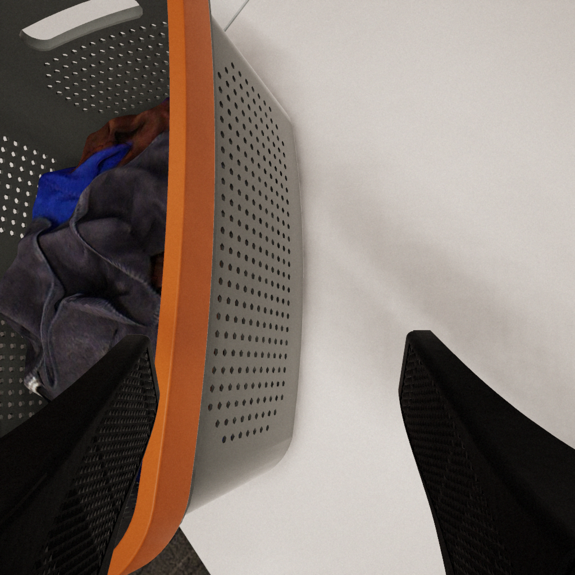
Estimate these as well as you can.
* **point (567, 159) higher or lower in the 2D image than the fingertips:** Higher.
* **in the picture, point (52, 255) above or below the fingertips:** Above.
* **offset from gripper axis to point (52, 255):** 0.187 m to the left; 0.094 m down.
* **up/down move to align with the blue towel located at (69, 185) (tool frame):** 0.053 m down.
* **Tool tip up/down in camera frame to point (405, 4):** Up.
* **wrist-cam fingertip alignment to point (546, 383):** 0.178 m to the right; 0.143 m down.
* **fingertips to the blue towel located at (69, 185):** 0.358 m.
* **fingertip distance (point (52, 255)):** 0.326 m.
